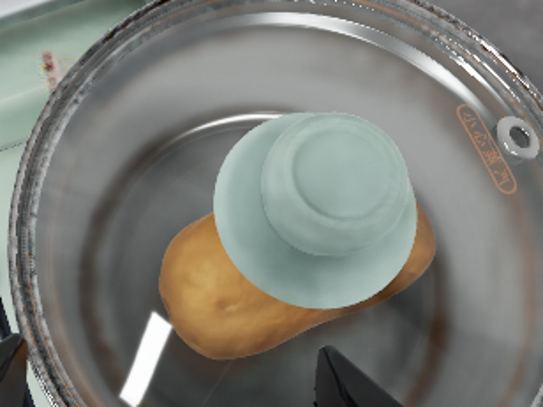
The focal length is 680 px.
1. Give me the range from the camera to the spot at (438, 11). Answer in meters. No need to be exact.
0.20
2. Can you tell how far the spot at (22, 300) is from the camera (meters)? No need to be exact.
0.17
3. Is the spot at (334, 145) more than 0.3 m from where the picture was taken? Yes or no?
No
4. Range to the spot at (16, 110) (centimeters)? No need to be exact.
25
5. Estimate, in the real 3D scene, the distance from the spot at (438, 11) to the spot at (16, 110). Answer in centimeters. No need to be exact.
15
